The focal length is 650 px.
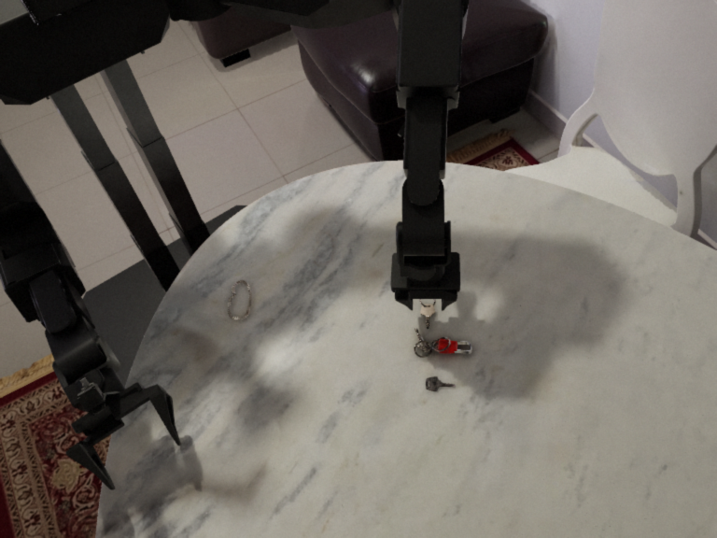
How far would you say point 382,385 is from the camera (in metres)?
1.001

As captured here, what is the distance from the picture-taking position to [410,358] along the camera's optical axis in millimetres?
1024

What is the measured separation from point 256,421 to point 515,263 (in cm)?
50.2

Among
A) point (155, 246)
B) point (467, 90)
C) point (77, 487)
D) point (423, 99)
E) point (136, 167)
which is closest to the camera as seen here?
point (423, 99)

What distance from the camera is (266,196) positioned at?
1.270 m

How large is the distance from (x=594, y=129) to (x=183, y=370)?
1.600 meters

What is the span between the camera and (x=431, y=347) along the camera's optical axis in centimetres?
102.0

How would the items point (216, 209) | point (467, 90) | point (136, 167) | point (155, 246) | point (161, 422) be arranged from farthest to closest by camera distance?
point (136, 167) → point (216, 209) → point (467, 90) → point (155, 246) → point (161, 422)

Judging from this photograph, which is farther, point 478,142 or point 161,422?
point 478,142

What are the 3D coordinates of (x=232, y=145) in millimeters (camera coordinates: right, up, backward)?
(-473, 466, -2454)

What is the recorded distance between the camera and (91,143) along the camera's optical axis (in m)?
1.135

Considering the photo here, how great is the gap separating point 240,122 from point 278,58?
0.411 metres

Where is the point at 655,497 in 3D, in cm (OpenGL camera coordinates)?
(39.3, -30.2, -86.0)

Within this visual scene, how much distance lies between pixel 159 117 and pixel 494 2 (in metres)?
1.363

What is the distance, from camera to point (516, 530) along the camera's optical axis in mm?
855

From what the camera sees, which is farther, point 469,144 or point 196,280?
point 469,144

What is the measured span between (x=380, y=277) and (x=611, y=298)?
37.8 cm

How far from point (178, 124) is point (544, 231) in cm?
182.6

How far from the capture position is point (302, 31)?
86.64 inches

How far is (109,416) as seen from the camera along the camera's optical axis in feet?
3.061

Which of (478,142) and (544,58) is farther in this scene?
(478,142)

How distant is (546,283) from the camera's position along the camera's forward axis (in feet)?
3.538

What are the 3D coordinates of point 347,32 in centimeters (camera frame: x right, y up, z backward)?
(-3.4, 74.9, -206.0)
